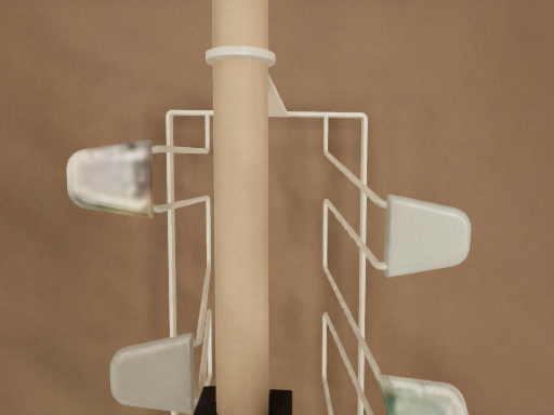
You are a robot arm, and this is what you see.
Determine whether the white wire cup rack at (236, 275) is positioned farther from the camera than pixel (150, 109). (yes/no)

no

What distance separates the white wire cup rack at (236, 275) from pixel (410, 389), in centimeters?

9.1 centimeters

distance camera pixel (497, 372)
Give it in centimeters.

36.1 centimeters

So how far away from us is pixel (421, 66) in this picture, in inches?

13.5 inches

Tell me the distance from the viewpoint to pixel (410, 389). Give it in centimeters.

17.8 centimeters

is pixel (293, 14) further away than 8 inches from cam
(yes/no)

yes

